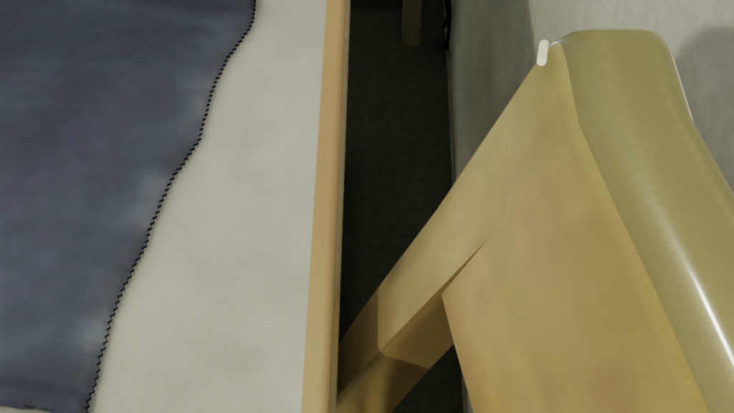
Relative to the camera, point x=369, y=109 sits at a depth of 1275 mm.
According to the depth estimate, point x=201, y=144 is 314 mm from the camera.
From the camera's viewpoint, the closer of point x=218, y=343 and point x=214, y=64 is point x=218, y=343.
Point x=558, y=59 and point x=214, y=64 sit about 218 mm from each other.
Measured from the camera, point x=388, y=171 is 1203 mm away.
